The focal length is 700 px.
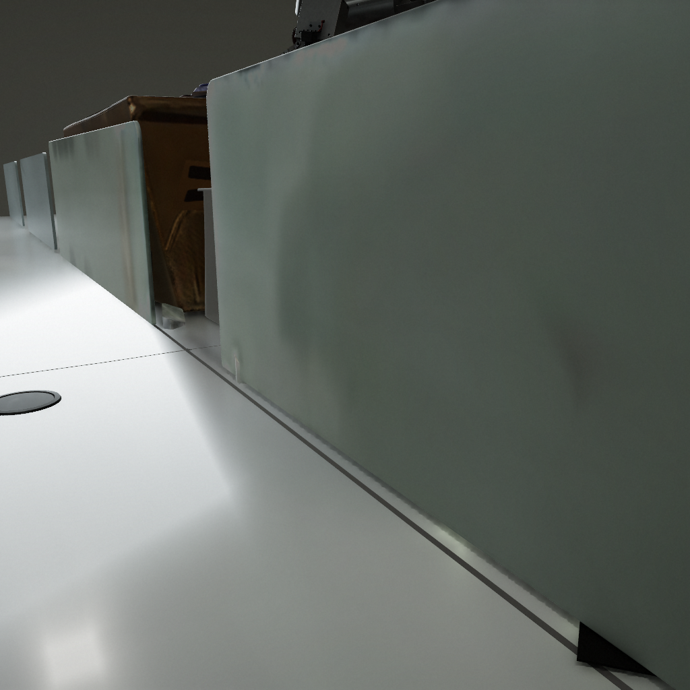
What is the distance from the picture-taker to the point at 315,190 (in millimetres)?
516

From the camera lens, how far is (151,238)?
1097 millimetres

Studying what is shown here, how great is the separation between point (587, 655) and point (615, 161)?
21.1 centimetres

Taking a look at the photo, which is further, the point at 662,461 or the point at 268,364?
the point at 268,364

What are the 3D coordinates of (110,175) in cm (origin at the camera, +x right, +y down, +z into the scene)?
(-37.5, -27.1, 112.5)

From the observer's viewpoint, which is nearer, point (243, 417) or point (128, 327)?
point (243, 417)

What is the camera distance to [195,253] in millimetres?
1073

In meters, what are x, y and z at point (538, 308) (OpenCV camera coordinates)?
(0.090, -0.017, 0.327)

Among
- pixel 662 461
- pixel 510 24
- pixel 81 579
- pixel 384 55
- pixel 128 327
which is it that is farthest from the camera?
pixel 128 327

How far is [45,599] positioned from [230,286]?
1.324 ft

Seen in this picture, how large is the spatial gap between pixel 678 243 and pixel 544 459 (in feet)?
0.405

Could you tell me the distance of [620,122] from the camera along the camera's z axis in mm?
273

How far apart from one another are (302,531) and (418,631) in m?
0.114

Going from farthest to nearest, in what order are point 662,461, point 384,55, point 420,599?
point 384,55 > point 420,599 > point 662,461

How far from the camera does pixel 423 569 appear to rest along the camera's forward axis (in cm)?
38.3

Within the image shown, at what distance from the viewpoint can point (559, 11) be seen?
0.293 metres

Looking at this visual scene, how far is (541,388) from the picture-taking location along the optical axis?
332mm

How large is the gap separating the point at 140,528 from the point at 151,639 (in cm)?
11.2

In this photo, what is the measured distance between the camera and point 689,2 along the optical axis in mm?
242

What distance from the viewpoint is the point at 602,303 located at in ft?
0.961

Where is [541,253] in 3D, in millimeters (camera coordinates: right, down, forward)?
(89, -42, 321)

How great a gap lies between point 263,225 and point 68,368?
13.04 inches

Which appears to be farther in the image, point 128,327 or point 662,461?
point 128,327
